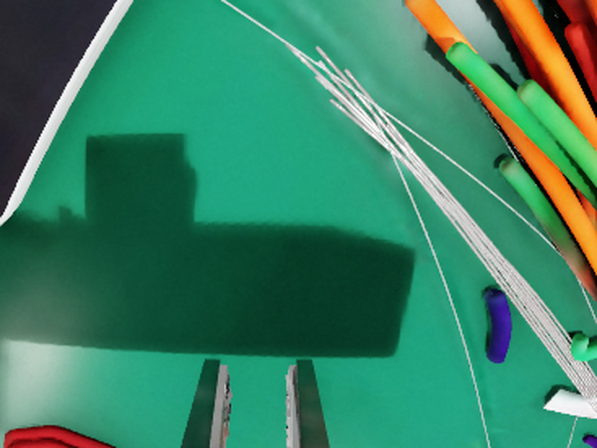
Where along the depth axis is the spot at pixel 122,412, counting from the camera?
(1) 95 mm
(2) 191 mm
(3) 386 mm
2
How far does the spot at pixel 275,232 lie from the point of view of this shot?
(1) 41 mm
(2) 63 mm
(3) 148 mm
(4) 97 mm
3
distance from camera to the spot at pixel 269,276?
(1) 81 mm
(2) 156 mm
2
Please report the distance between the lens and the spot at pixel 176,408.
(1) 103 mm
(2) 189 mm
2
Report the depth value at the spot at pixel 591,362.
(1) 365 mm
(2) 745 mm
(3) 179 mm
3
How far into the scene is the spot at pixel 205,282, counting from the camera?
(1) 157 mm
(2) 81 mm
1
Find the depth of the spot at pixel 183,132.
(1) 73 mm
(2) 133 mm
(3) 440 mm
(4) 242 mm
2
